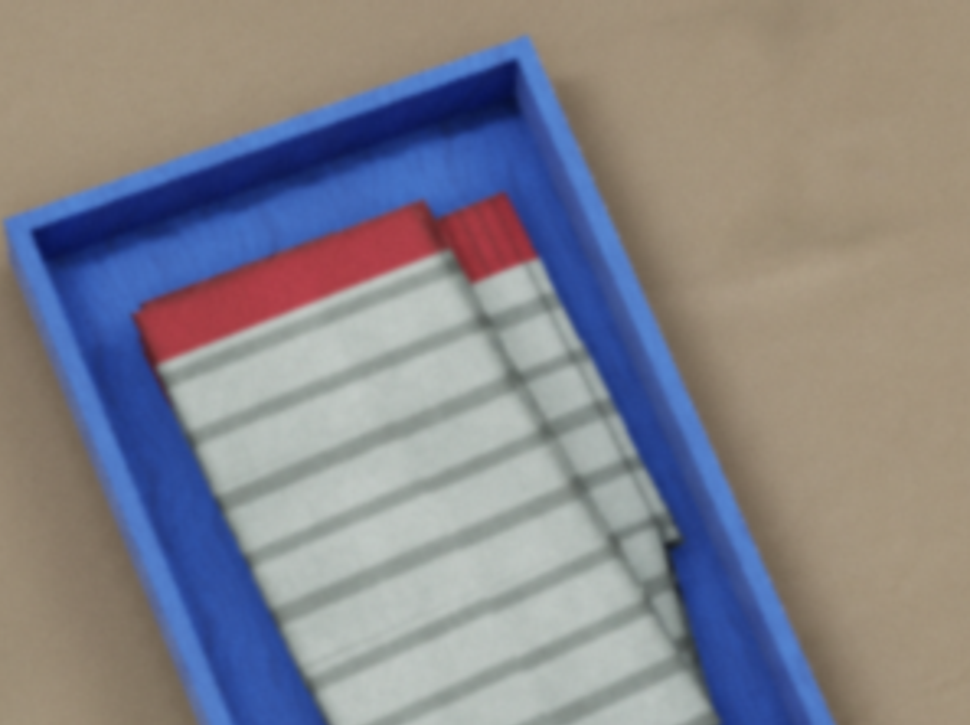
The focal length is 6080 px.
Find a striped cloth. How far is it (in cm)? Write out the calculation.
Location: (383, 442)
Edge pixels: (265, 604), (626, 428)
Apparent size = sqrt((626 - 265)^2 + (604 - 428)^2) = 402 px
True size ≈ 16.0 cm
Distance = focal length * true size / apparent size = 6080 * 16.0 / 402 = 242.0 cm
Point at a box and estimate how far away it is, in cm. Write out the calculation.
Location: (194, 602)
Edge pixels: (150, 604), (685, 386)
Apparent size = sqrt((685 - 150)^2 + (604 - 386)^2) = 578 px
True size ≈ 22.5 cm
Distance = focal length * true size / apparent size = 6080 * 22.5 / 578 = 236.7 cm
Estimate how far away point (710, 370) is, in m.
2.411
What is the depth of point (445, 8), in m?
2.459
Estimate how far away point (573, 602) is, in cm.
235.0
